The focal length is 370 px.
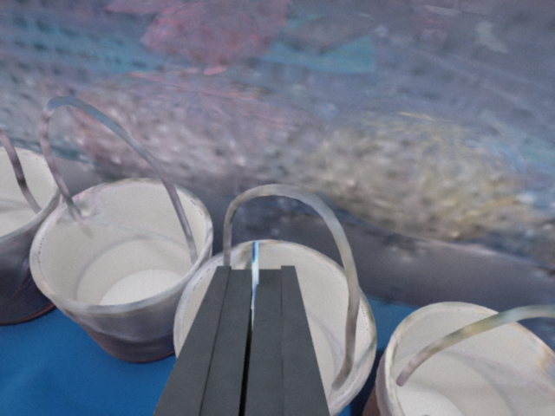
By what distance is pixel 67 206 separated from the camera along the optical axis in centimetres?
17.0

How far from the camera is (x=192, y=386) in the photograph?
78mm

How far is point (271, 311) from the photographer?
0.335ft

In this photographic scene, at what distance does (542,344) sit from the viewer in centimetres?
14.0

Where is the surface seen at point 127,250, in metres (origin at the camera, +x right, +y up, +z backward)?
(-0.084, -0.024, -0.208)

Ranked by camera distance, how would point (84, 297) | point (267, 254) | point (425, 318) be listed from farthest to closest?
point (84, 297) → point (267, 254) → point (425, 318)

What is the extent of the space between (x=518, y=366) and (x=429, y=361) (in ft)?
0.122

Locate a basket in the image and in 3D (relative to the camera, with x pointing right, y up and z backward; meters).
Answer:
(119, 276), at (-0.091, -0.040, -0.214)

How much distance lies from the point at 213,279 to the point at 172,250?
0.343 ft

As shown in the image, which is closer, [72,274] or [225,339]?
[225,339]

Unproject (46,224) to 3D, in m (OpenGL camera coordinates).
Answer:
(-0.100, -0.007, -0.161)

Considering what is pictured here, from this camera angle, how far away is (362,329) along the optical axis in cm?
14.3

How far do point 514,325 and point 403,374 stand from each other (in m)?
0.054

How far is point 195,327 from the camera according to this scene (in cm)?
9.5

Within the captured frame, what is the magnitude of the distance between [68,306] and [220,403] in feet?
0.291

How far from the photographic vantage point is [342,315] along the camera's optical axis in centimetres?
16.0

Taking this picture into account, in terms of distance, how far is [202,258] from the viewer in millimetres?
156

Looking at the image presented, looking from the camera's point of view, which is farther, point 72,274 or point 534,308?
point 72,274
